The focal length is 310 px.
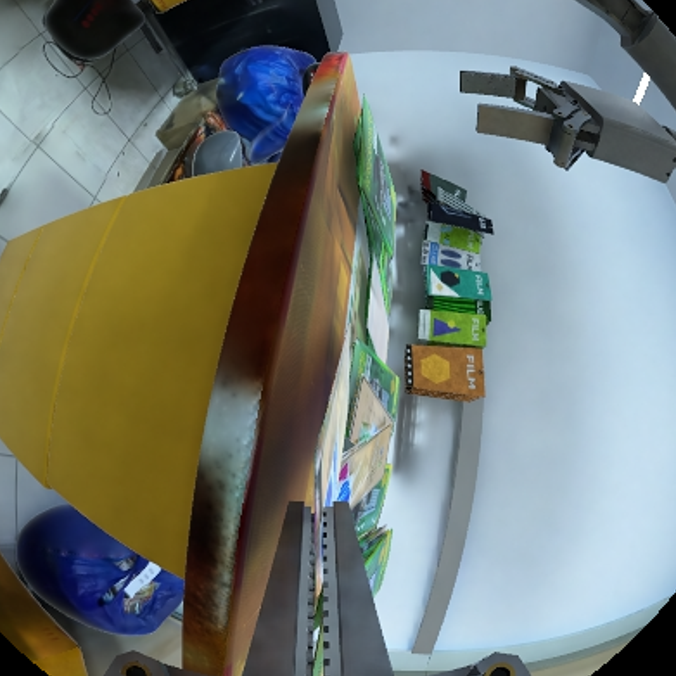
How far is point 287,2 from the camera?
0.719 meters

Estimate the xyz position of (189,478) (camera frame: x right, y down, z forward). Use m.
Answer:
(-0.120, 0.118, 0.218)

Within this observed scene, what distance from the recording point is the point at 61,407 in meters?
0.267

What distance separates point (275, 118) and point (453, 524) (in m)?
1.454

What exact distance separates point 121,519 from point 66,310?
28.9 centimetres

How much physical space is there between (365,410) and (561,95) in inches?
13.64

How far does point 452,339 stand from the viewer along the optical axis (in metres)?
0.791

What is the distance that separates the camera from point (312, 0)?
71.4 centimetres

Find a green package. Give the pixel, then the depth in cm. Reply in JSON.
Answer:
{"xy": [365, 185], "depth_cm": 20.7}

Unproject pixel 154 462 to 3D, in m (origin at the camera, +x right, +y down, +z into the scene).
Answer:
(-0.159, 0.114, 0.227)

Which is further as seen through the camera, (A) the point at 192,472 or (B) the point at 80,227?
(B) the point at 80,227

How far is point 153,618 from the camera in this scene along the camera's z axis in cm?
59.8

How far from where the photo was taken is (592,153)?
157 mm

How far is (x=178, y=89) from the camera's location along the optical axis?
3.278 feet

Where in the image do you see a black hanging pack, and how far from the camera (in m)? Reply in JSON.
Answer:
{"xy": [445, 215], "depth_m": 0.826}

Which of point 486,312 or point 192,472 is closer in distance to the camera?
point 192,472

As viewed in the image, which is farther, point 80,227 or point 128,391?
point 80,227

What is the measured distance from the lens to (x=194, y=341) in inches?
9.96

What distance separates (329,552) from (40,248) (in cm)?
71.0
